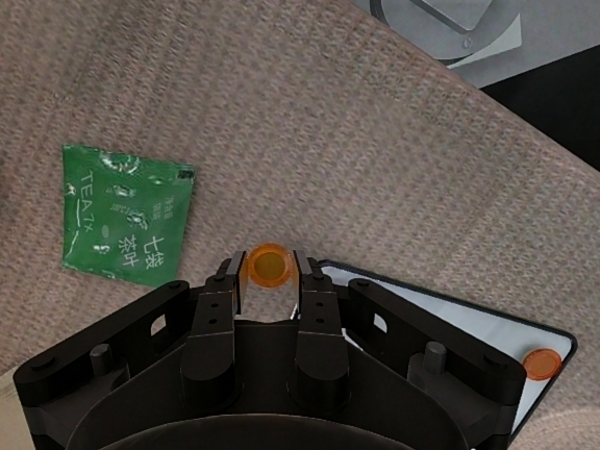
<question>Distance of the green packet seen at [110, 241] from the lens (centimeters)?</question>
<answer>Its depth is about 17.3 cm.</answer>
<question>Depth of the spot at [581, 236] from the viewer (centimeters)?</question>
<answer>Roughly 22.2 cm from the viewpoint.</answer>
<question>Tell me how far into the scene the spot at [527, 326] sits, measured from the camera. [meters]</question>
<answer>0.232 m or so.</answer>
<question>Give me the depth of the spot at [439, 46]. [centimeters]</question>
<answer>About 38.5 cm.</answer>
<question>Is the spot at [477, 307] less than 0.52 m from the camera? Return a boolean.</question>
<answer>true</answer>
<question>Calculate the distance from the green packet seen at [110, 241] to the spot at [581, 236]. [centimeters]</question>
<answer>approx 35.3 cm</answer>
